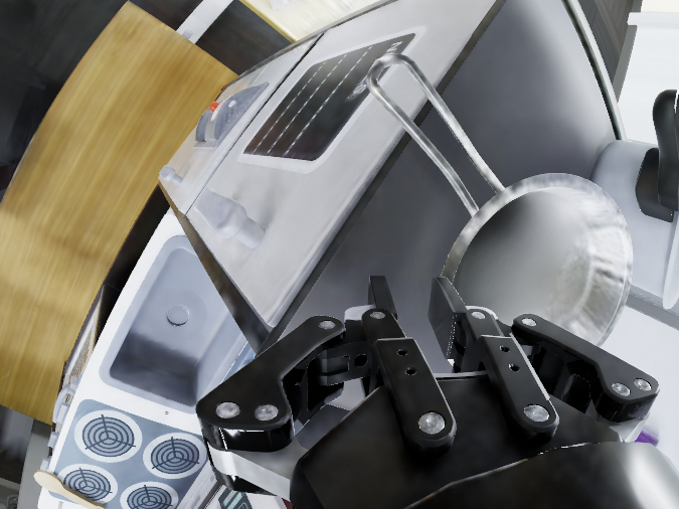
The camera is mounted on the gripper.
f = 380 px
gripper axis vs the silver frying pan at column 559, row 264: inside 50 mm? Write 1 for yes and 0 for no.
0
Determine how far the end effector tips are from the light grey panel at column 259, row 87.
385 mm
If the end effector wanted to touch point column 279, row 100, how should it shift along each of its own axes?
left by 88 mm, up by 108 mm, forward by 240 mm
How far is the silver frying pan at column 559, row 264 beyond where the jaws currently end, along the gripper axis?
27 mm
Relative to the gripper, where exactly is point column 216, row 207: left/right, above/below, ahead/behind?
left by 100 mm, up by 31 mm, forward by 50 mm
